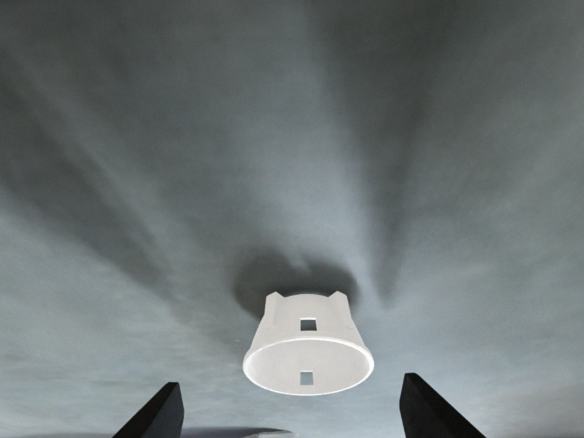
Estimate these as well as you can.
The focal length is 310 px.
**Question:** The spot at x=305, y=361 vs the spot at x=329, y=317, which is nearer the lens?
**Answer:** spot at x=329, y=317

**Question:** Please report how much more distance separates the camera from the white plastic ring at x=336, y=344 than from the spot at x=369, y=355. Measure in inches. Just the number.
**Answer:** 0.9

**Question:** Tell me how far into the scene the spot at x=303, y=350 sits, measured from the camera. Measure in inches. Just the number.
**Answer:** 4.4

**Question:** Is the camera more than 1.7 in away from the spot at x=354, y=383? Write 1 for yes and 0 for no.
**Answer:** 1

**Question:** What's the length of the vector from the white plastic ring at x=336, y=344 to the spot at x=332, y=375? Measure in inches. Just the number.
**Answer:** 0.4

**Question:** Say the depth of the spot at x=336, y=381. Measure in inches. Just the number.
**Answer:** 4.1

